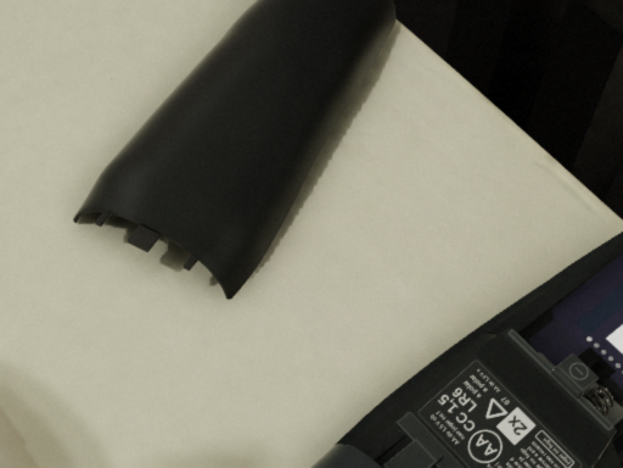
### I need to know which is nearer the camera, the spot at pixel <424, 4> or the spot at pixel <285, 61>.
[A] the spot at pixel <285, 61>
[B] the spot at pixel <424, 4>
[A] the spot at pixel <285, 61>

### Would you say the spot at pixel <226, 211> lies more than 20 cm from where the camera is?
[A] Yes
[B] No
[A] Yes

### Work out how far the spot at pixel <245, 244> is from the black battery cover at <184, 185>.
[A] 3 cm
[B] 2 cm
[B] 2 cm

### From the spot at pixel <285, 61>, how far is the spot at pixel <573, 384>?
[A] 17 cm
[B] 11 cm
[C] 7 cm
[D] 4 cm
[B] 11 cm

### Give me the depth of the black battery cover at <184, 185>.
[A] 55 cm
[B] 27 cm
[B] 27 cm

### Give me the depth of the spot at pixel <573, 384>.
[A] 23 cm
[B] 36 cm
[A] 23 cm

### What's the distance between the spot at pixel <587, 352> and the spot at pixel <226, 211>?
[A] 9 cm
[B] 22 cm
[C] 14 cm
[A] 9 cm

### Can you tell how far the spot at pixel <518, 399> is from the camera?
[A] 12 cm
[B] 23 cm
[B] 23 cm

